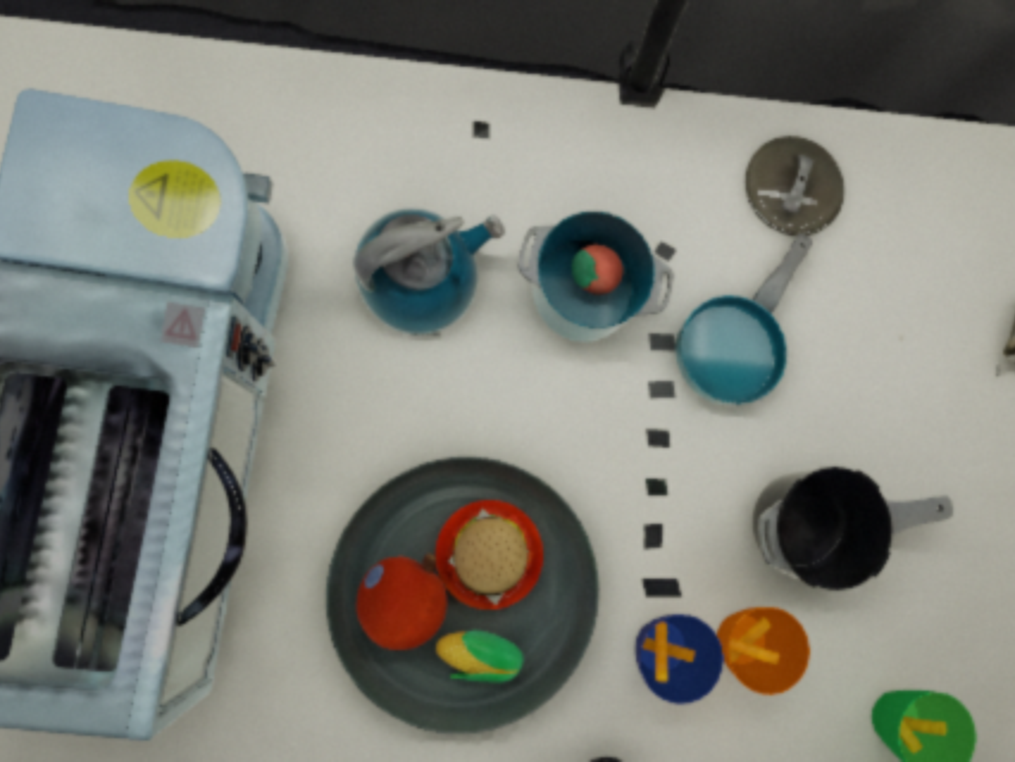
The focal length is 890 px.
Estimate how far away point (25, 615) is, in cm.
63.0
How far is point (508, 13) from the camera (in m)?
1.577
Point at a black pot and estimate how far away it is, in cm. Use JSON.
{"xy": [823, 541], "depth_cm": 91.2}
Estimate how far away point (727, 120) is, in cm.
96.7
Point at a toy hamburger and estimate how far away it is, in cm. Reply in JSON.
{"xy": [477, 565], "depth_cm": 78.7}
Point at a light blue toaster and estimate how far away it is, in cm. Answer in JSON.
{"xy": [79, 486], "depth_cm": 64.8}
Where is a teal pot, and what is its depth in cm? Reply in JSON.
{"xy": [589, 322], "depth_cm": 90.9}
